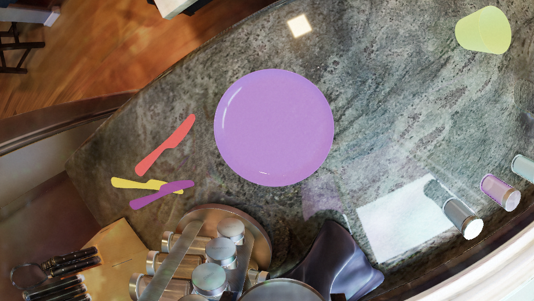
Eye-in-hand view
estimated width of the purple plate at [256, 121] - 19 cm
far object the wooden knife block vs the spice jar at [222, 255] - The wooden knife block
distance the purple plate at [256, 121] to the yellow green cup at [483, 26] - 43 cm
